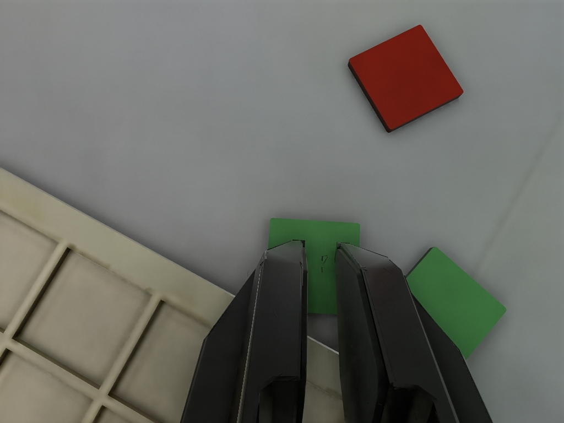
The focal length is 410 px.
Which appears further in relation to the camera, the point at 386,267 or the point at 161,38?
the point at 161,38

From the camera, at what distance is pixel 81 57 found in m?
0.126

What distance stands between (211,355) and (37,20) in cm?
12.3

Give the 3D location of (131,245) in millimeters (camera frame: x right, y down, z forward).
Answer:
(-40, 9, 110)

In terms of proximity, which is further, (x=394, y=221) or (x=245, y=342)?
(x=394, y=221)

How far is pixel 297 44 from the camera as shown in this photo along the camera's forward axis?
0.413ft

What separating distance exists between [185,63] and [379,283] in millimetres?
91

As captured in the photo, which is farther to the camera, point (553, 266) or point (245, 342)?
point (553, 266)

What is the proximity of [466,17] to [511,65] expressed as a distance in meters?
0.020

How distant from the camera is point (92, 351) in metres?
0.108

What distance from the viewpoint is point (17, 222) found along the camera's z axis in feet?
0.373

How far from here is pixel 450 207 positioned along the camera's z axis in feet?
0.384

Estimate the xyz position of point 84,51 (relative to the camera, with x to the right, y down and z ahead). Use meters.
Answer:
(-0.060, -0.049, 0.126)

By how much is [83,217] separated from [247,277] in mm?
47

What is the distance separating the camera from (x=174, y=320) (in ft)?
0.357

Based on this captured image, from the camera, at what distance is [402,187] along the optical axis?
0.387 feet

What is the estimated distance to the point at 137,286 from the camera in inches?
4.25
